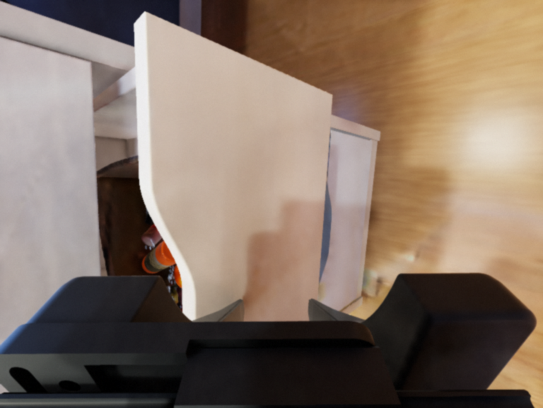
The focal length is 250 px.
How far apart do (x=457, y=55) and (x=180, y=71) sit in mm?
485

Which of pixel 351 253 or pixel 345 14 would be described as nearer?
pixel 351 253

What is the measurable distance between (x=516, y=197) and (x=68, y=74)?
1.751ft

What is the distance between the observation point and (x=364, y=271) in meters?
0.541

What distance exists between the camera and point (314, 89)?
0.184 meters

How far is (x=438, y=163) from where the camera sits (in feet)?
1.420

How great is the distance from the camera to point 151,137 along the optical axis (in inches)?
4.33

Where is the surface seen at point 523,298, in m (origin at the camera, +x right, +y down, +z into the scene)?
(0.371, 0.139, 0.368)

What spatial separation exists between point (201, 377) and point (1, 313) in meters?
0.190

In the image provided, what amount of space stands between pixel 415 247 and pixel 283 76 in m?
0.434

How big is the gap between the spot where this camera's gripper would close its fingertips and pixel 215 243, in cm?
5.5

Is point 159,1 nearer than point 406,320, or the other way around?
point 406,320

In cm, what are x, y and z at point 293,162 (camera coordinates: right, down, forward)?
(1.5, -2.9, 17.8)

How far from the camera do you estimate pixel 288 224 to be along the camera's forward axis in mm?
183

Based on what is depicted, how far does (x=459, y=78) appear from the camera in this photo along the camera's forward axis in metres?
0.406

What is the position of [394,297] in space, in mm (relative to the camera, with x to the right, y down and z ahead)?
(26, 20, 53)

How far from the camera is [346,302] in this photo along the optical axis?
1.585 ft

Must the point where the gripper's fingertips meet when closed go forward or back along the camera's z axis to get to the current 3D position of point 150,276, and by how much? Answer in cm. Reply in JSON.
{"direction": "back", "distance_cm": 10.5}

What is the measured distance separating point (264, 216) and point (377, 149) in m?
0.423

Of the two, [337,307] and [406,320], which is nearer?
[406,320]

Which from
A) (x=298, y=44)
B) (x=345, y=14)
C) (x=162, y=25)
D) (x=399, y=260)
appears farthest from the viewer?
(x=298, y=44)

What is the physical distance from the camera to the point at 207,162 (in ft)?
0.428

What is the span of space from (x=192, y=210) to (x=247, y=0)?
880 millimetres

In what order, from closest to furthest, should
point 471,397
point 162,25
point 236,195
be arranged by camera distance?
1. point 471,397
2. point 162,25
3. point 236,195

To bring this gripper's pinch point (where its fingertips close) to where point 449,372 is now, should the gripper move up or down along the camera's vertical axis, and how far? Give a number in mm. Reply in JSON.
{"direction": "up", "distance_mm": 29}

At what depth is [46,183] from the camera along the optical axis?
15.3 cm

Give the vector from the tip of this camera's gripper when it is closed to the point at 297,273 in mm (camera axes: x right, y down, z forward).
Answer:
(18, -8, 43)
